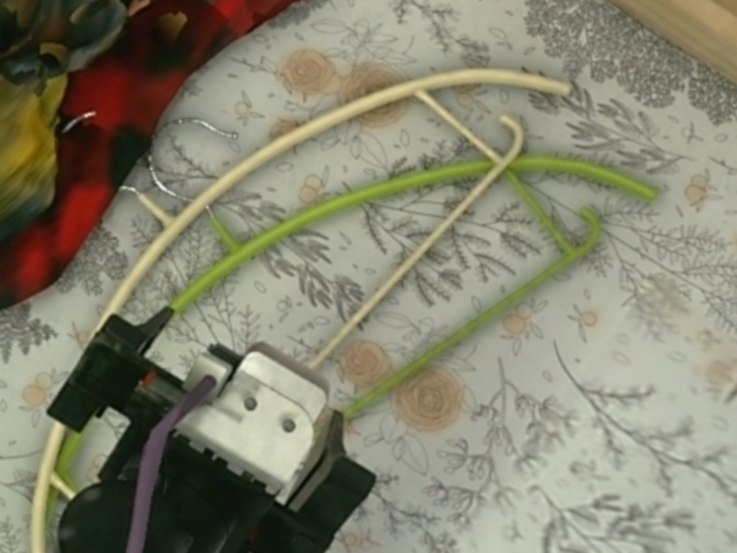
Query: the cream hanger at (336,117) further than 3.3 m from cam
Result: no
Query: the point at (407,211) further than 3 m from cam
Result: no
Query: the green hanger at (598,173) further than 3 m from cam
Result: no
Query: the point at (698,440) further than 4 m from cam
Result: no
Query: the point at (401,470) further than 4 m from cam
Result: no
